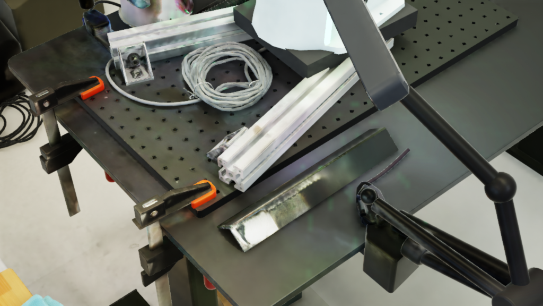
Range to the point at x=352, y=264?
about 1889 mm
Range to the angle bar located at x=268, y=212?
about 1016 mm
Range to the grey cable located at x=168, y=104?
about 1159 mm
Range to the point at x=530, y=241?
about 1926 mm
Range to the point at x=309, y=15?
about 1118 mm
